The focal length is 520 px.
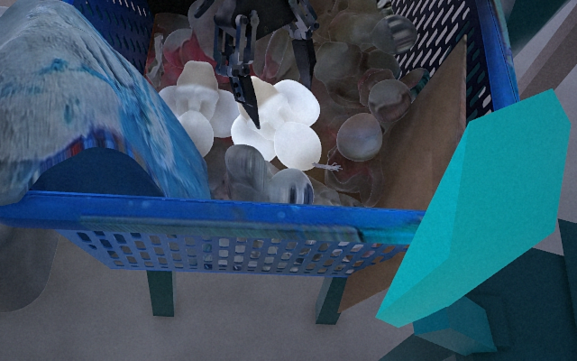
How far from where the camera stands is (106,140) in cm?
36.6

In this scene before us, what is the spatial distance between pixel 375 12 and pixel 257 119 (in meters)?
0.23

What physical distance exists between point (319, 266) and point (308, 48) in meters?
0.22

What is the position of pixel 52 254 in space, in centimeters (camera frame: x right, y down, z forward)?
(-39.2, 12.2, 86.8)

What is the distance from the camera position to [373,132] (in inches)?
19.52

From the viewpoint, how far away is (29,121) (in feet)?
1.12

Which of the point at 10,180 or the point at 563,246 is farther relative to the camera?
the point at 563,246

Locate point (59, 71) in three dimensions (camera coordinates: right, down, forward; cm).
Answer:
(-15.5, -7.4, 35.5)

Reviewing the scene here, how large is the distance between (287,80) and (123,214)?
0.28 meters

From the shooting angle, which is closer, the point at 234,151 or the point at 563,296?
the point at 234,151

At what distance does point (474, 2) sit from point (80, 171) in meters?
0.40

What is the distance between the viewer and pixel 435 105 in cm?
48.8

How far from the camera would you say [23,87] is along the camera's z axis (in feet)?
1.14

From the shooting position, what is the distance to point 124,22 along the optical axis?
0.58 metres

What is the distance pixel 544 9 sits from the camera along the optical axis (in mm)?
520

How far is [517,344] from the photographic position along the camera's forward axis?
1.694ft

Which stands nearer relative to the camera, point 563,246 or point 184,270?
point 184,270
